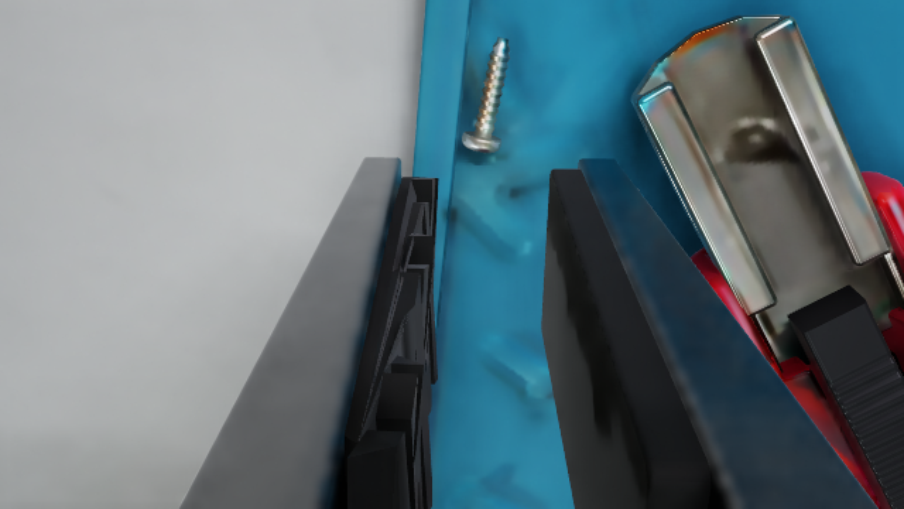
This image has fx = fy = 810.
which way in the cam pic up or down so the jaws face the loose silver screw
[A] up
[B] down
A
Before approaching the point at <229, 85>, how far must I move horizontally and vertically to be lined up?
[A] 0.033m to the left; 0.012m up
[B] 0.033m to the right; 0.012m up
A
How far ahead along the tool axis is the point at <229, 85> from the TCP?
[A] 0.101m
[B] 0.027m
[C] 0.053m
B
What's the horizontal offset of the loose silver screw from the tool tip in this view (m)?
0.001m to the right.
Say whether the point at <125, 0> is left of the gripper.
[A] Yes
[B] No
A
